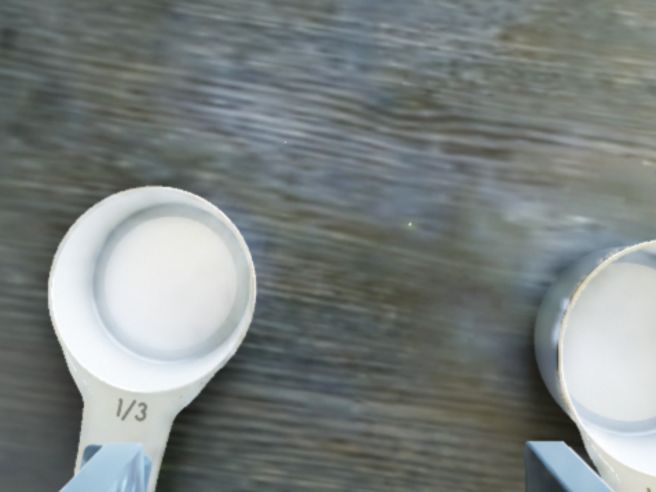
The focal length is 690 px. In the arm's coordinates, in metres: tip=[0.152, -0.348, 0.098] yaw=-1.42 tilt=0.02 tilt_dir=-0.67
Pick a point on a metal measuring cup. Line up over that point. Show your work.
Metal measuring cup: pixel (171, 304)
Spot straight below the gripper: (325, 371)
Error right in the picture ≈ -0.054 m
Error up in the picture ≈ 0.023 m
Picture right, in the arm's axes = (cos(yaw), sin(yaw)) = (cos(-1.42), sin(-1.42)) = (0.150, -0.989)
Picture up, in the arm's axes = (-sin(yaw), cos(yaw)) = (0.989, 0.150)
Move = error right × picture right + error up × picture up = -0.054 × (0.150, -0.989) + 0.023 × (0.989, 0.150) = (0.015, 0.057) m
New position = tip + move = (0.152, -0.348) + (0.015, 0.057) = (0.167, -0.291) m
Length of the move = √(0.015² + 0.057²) = 0.059 m
Lined up already (within 0.02 m)? 0.059 ≥ 0.02, so no
